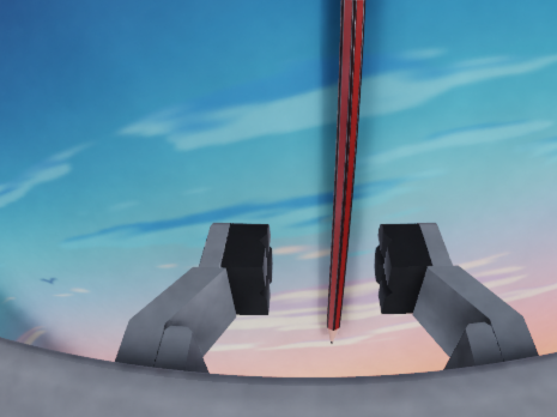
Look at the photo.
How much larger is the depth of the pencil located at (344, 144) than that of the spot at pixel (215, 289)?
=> The difference in camera distance, the pencil located at (344, 144) minus the spot at pixel (215, 289), is 3.7 centimetres.
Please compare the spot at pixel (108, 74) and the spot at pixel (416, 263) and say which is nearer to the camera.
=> Checking the spot at pixel (108, 74) against the spot at pixel (416, 263), the one with less depth is the spot at pixel (416, 263).
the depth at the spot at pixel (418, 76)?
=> In this image, the depth of the spot at pixel (418, 76) is roughly 10.9 centimetres.
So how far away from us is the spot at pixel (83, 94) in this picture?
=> The range from the camera to the spot at pixel (83, 94) is 12.2 centimetres.
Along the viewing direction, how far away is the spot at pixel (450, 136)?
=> The scene depth at the spot at pixel (450, 136) is 12.1 centimetres.
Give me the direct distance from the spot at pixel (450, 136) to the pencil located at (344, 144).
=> As the crow flies, the spot at pixel (450, 136) to the pencil located at (344, 144) is 3.8 centimetres.
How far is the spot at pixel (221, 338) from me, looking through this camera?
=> The distance between the lens and the spot at pixel (221, 338) is 20.8 centimetres.
